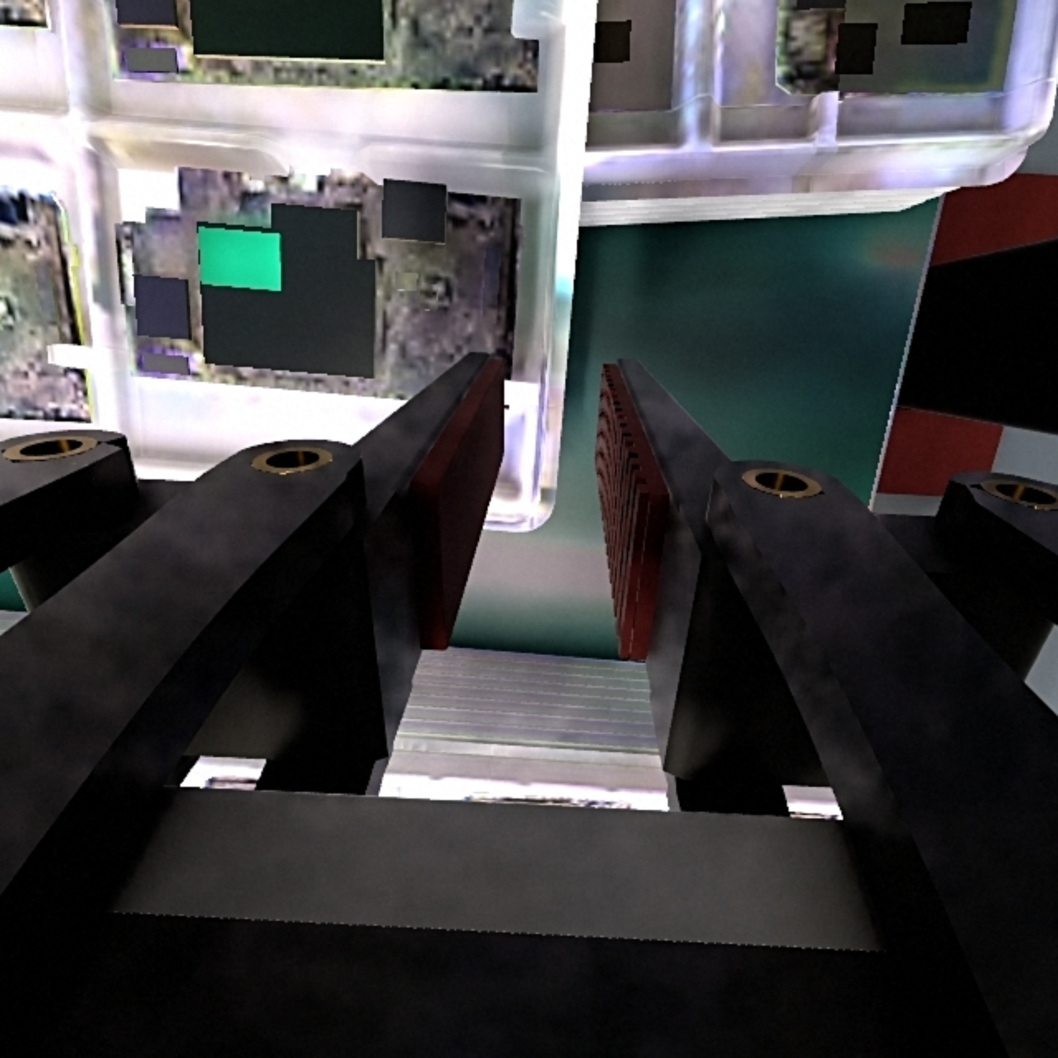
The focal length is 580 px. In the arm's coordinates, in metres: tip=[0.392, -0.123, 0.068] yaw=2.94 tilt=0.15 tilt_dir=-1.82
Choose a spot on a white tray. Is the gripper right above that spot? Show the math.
White tray: at (723, 66)
Spot straight below the gripper: (552, 400)
Offset right in the picture ~ 0.038 m
Offset up in the picture ~ 0.080 m
Picture right, in the arm's axes = (cos(yaw), sin(yaw)) = (cos(2.94), sin(2.94)) = (-0.980, 0.200)
Picture up, in the arm's axes = (-sin(yaw), cos(yaw)) = (-0.200, -0.980)
Move = offset right * picture right + offset up * picture up = 0.038 * (-0.980, 0.200) + 0.080 * (-0.200, -0.980) = (-0.053, -0.071) m
Target = tip + move = (0.392, -0.123) + (-0.053, -0.071) = (0.339, -0.194) m
Distance to move = sqrt((-0.053)**2 + (-0.071)**2) = 0.089 m
Lined up (within 0.02 m)? 0.089 >= 0.02, so no
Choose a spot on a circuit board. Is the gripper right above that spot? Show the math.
Circuit board: at (356, 283)
Spot straight below the gripper: (552, 400)
Offset right in the picture ~ -0.048 m
Offset up in the picture ~ 0.026 m
Picture right, in the arm's axes = (cos(yaw), sin(yaw)) = (cos(2.94), sin(2.94)) = (-0.980, 0.200)
Picture up, in the arm's axes = (-sin(yaw), cos(yaw)) = (-0.200, -0.980)
Move = offset right * picture right + offset up * picture up = -0.048 * (-0.980, 0.200) + 0.026 * (-0.200, -0.980) = (0.042, -0.035) m
Target = tip + move = (0.392, -0.123) + (0.042, -0.035) = (0.434, -0.158) m
Distance to move = sqrt(0.042**2 + (-0.035)**2) = 0.055 m
Lined up (within 0.02 m)? 0.055 >= 0.02, so no
